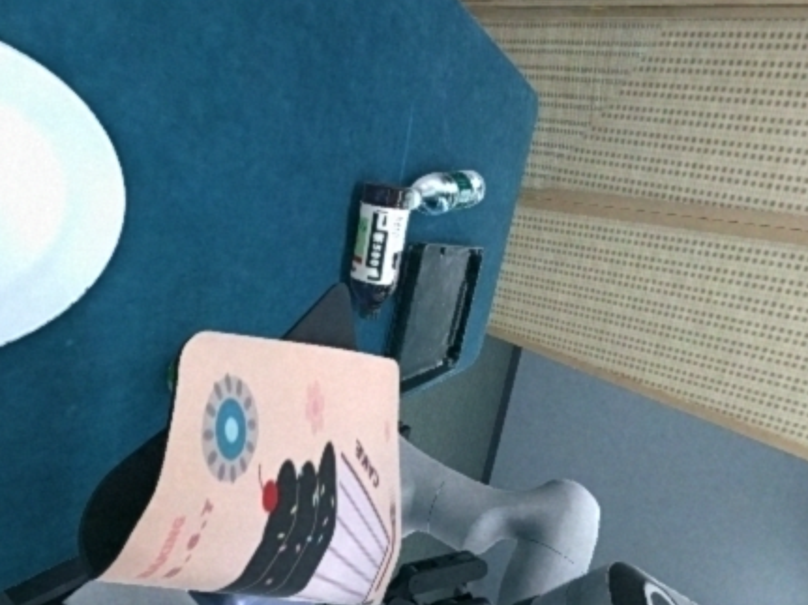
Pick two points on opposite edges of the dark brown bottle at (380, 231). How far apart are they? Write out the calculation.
Actual size ≈ 17.5 cm
Edges: (369, 308), (388, 185)
Size in pixels = sqrt((388 - 369)^2 + (308 - 185)^2) = 124 px
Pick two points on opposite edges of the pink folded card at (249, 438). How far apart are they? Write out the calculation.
Actual size ≈ 10.3 cm
Edges: (233, 593), (260, 337)
Size in pixels = sqrt((260 - 233)^2 + (593 - 337)^2) = 257 px
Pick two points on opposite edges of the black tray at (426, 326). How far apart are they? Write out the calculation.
Actual size ≈ 28.4 cm
Edges: (415, 389), (446, 243)
Size in pixels = sqrt((446 - 415)^2 + (389 - 243)^2) = 149 px
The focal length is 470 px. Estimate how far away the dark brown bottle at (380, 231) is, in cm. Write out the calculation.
Depth = focal length * actual size / size in pixels = 470 * 17.5 / 124 = 66.3 cm
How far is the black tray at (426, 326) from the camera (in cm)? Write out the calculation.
Depth = focal length * actual size / size in pixels = 470 * 28.4 / 149 = 89.6 cm
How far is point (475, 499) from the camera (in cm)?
78.0
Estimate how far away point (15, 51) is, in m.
0.295
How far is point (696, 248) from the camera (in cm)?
118.2
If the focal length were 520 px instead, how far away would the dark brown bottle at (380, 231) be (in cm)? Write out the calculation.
Depth = focal length * actual size / size in pixels = 520 * 17.5 / 124 = 73.4 cm
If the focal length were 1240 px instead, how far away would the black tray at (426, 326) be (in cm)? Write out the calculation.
Depth = focal length * actual size / size in pixels = 1240 * 28.4 / 149 = 236.3 cm
